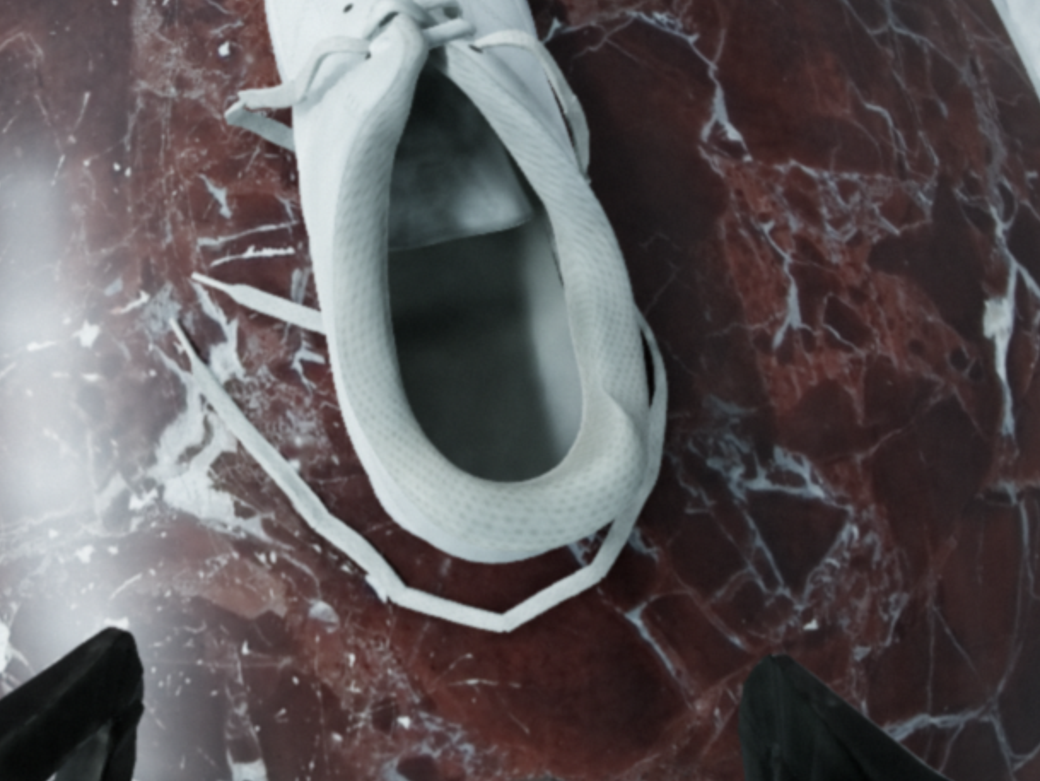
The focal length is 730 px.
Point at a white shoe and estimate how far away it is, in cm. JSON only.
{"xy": [458, 224], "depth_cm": 19.0}
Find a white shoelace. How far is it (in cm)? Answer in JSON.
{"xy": [231, 416], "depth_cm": 24.5}
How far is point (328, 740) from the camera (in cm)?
22.8
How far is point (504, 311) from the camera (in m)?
0.215
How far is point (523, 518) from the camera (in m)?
0.124
